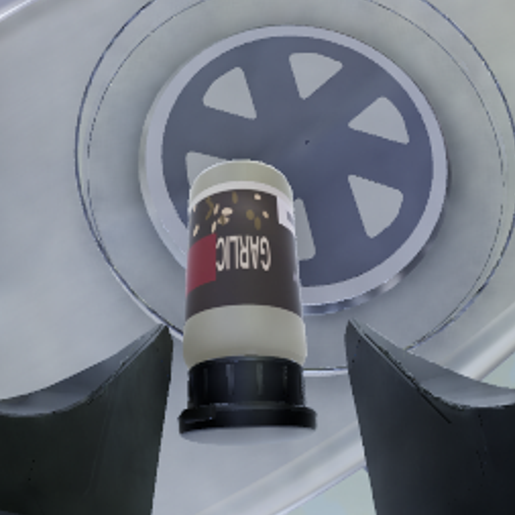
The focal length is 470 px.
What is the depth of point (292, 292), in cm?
14.9
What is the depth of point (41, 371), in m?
0.195
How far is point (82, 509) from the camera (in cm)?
7.0
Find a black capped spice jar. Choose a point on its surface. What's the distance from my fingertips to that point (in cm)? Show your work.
Where the fingertips would meet: pixel (256, 318), depth ≈ 14.3 cm
Black capped spice jar: pixel (243, 196), depth ≈ 16.0 cm
Ahead = object depth − fingertip depth = 16.0 − 14.3 = 1.7 cm
Right of the fingertips ≈ -0.5 cm
Down from the fingertips ≈ -3.9 cm
Total distance = √(ahead² + right² + down²) = √(1.7² + (-0.5)² + (-3.9)²) = 4.3 cm
